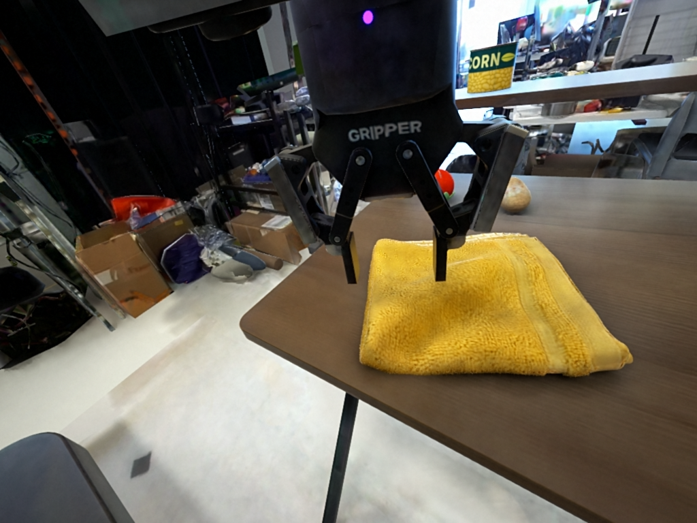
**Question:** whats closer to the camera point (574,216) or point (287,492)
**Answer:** Point (574,216).

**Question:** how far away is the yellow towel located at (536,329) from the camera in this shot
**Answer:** 0.195 meters.

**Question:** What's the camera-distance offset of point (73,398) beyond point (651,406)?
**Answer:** 0.917 meters.

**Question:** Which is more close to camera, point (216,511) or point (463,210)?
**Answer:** Point (463,210).

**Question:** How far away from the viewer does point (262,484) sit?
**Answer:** 0.752 meters.

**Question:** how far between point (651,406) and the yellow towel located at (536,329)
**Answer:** 0.067 meters.

